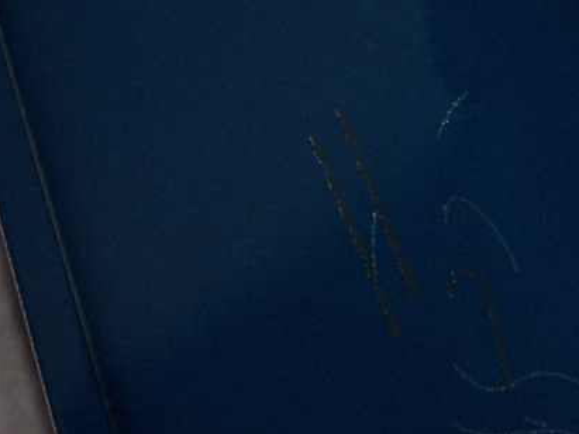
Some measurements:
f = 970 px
Depth of pixel (537, 138) from the viewer (cm)? Just the number.

21.3

Depth of pixel (173, 212) from the viewer (cm)? Just the number.

19.5

Depth of pixel (123, 117) from the viewer (cm)? Just the number.

20.2

Depth of pixel (438, 267) from the viewer (cm)? Just the number.

19.7

